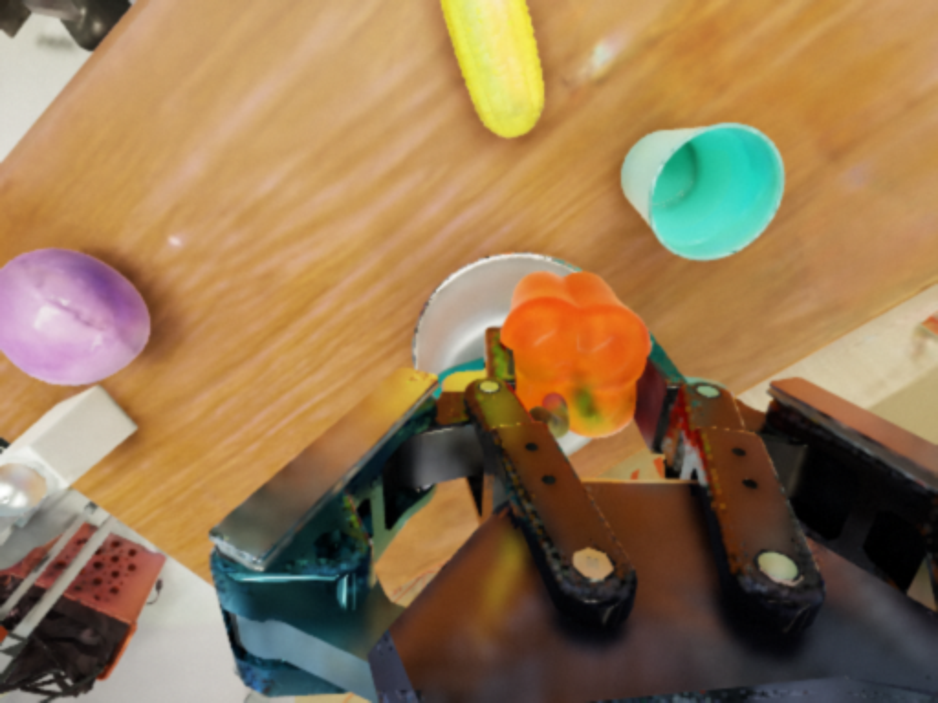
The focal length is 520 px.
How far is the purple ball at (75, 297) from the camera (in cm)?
25.2
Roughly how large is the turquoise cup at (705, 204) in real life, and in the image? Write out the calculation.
Actual size ≈ 5.1 cm
Edge pixels: (697, 128), (712, 259)
Apparent size = sqrt((712 - 697)^2 + (259 - 128)^2) = 132 px
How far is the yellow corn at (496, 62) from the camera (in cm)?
21.1
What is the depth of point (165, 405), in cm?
31.9
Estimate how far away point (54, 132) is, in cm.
25.1
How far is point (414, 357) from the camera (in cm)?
30.0
